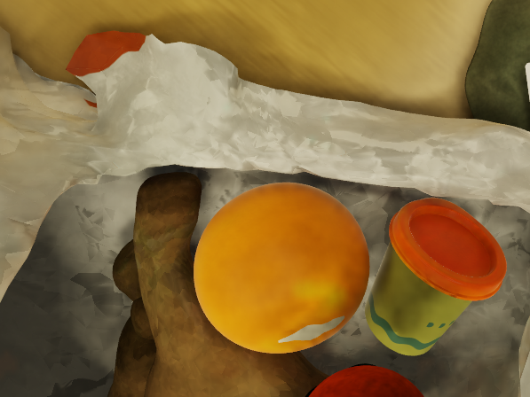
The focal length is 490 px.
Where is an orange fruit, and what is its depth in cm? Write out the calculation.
Location: (283, 268)
Opposite edges: (201, 307), (360, 228)
Span in pixels = √((360 - 201)² + (307 - 228)²) = 178 px
Physical span ≈ 6.8 cm
Distance from the camera = focal length × physical span / span in pixels = 490 × 6.8 / 178 = 18.7 cm
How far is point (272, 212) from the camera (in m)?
0.18
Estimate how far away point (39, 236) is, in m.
0.24
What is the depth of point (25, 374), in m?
0.27
